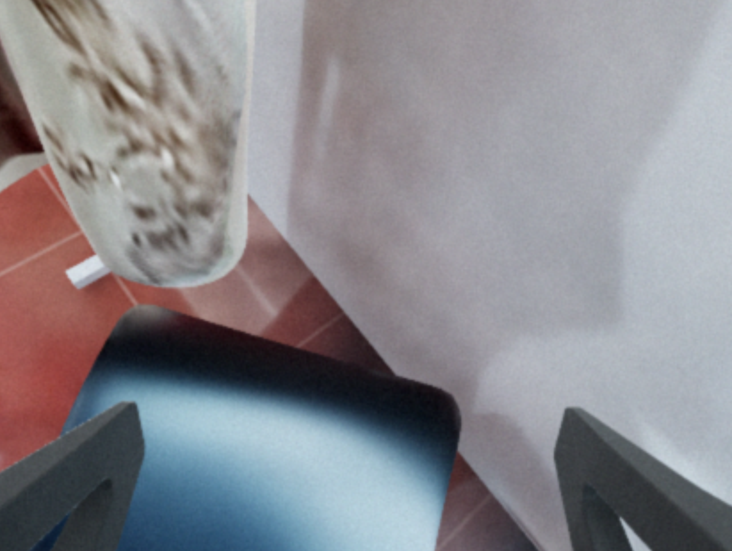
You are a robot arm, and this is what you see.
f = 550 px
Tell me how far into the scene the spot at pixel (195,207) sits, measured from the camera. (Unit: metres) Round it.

0.43 metres.

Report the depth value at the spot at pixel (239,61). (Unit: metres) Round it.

0.34 metres.

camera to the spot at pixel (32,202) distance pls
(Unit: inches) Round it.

40 inches.

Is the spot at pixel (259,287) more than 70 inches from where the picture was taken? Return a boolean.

False

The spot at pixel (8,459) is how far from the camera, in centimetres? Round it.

85 centimetres.

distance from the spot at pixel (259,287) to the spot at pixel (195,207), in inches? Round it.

24 inches.

